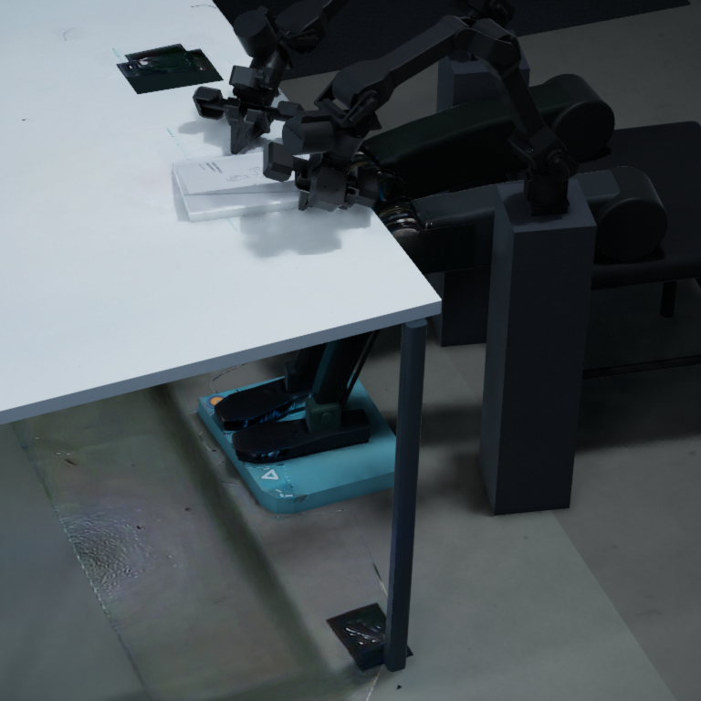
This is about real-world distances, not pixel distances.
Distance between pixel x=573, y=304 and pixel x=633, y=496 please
49 cm or so.
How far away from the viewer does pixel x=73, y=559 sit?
Depth: 420 cm.
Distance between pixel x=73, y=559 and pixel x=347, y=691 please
Close to 58 cm.
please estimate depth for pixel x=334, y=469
Close to 434 cm.
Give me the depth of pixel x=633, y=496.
Estimated at 435 cm.
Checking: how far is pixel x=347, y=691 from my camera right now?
I'd say 396 cm.
